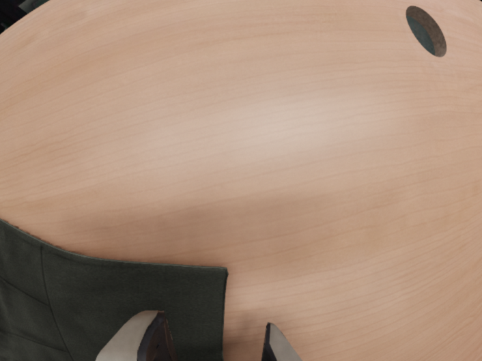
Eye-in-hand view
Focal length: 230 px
[request] Say the depth of the spot at x=194, y=265.
[reply] Approx. 0.110 m
[request] Does the extended centerline of the gripper come within 0.05 m of the spot at x=212, y=235? (yes/no)
[reply] Yes
[request] Is the spot at x=194, y=265 sitting left or right of the fingertips?
[reply] Left
[request] In which lateral direction, left or right, does the spot at x=303, y=309 sit relative to the gripper?
[reply] Right
[request] If the hand keeps moving straight where it points, how far until the fingertips are level with the spot at x=303, y=309?
[reply] Approx. 0.013 m
